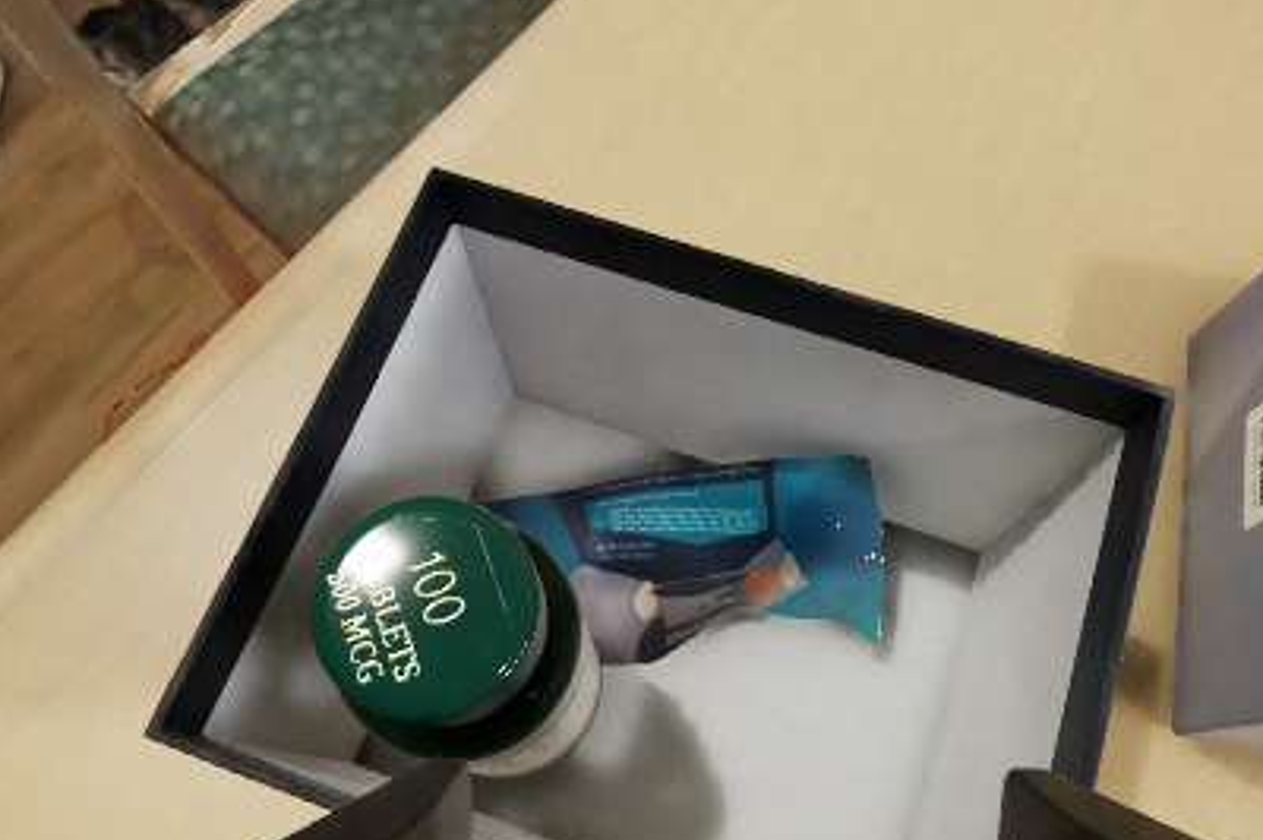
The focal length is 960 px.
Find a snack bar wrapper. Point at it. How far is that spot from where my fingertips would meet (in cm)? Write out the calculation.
Where the fingertips would meet: pixel (733, 809), depth ≈ 10.7 cm
Snack bar wrapper: pixel (794, 557), depth ≈ 25.2 cm
Forward = object depth - fingertip depth = 25.2 - 10.7 = 14.5 cm
Right of the fingertips ≈ 2.9 cm
Down from the fingertips ≈ -2.2 cm
Total distance = √(forward² + right² + down²) = √(14.5² + 2.9² + (-2.2)²) = 14.9 cm
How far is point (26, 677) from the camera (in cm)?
27.2
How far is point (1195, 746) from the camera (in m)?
0.263
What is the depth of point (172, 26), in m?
1.226
